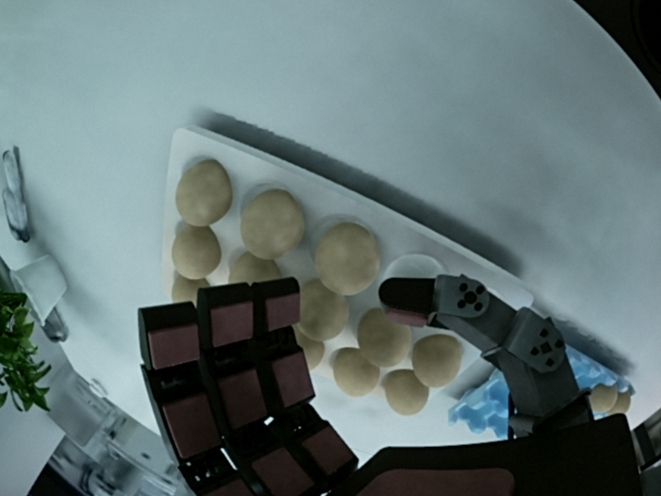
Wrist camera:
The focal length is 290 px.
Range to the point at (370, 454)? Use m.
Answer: 0.398 meters
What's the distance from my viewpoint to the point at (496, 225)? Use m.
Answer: 0.183 meters
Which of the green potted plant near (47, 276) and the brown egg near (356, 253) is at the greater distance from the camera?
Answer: the green potted plant
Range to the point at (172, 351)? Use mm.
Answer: 107 millimeters
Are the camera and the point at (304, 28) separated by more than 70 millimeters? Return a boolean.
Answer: true
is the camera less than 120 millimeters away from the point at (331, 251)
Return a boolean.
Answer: false
